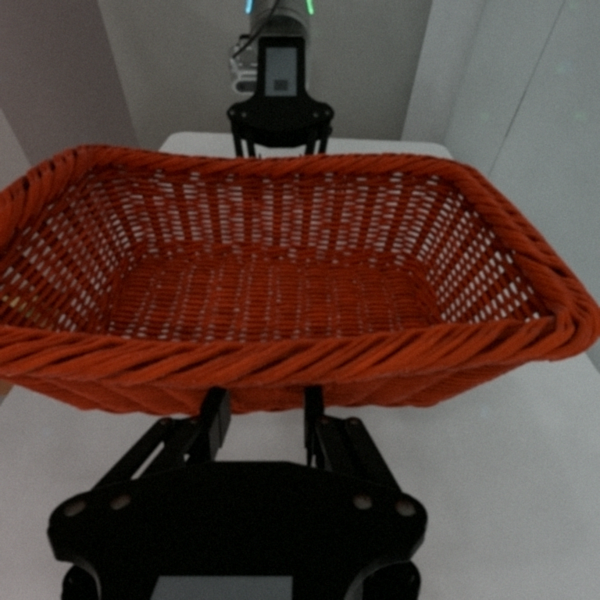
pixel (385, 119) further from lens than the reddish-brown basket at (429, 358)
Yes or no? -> yes
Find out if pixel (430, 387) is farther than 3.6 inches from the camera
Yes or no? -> yes
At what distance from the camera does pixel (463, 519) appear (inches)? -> Roughly 10.0 inches from the viewpoint.
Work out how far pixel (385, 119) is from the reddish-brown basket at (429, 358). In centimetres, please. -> It's about 82.9 centimetres.
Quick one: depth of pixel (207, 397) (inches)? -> The camera is 5.6 inches from pixel (207, 397).
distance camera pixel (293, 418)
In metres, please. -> Approximately 0.303 metres.
